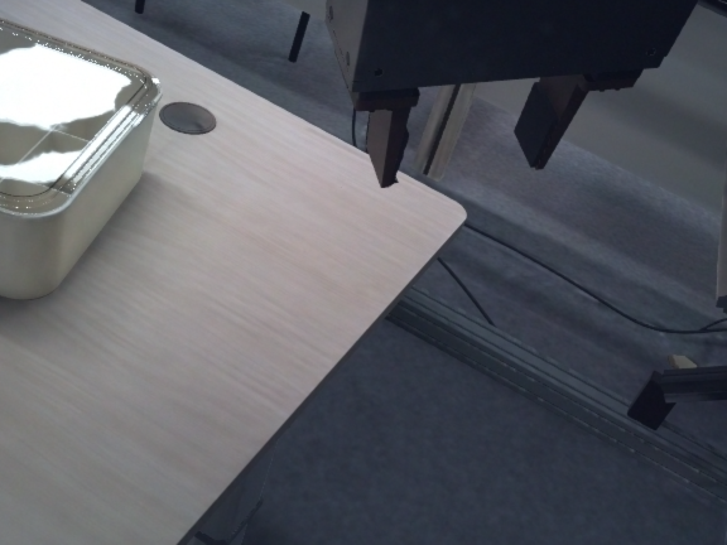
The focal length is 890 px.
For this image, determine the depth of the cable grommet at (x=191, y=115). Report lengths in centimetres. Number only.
79.9
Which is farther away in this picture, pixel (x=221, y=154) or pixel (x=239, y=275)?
pixel (x=221, y=154)
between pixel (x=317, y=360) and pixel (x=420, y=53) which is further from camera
pixel (x=317, y=360)
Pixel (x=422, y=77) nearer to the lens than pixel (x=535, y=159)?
yep
